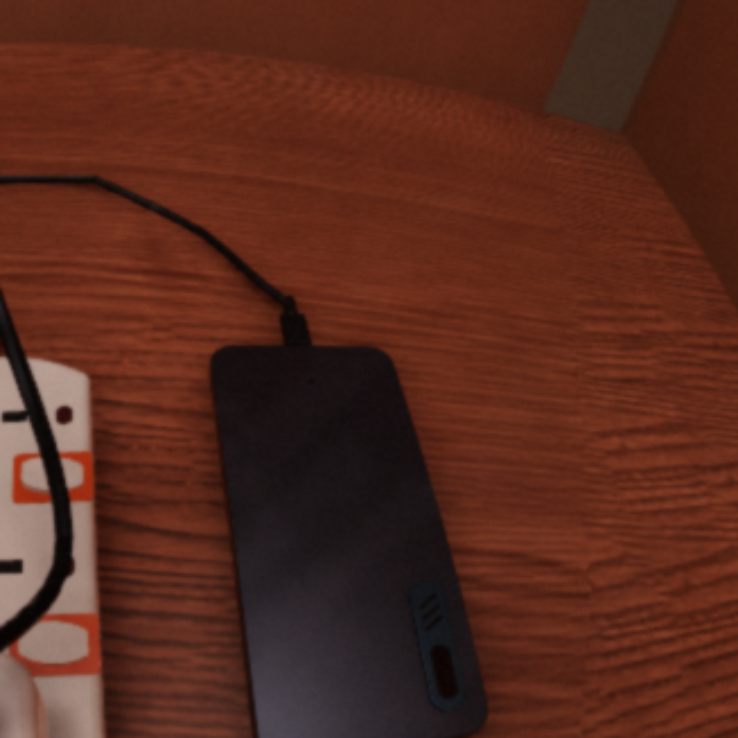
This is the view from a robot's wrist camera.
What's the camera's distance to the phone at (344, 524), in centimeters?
23.6 centimeters

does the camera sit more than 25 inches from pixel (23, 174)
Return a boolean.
false

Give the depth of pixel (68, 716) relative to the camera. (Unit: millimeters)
149 millimeters

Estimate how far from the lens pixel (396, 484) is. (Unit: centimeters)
25.3 centimeters

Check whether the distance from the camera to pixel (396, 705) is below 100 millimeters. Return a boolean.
false

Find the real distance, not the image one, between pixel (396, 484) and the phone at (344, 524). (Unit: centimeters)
2.7 centimeters

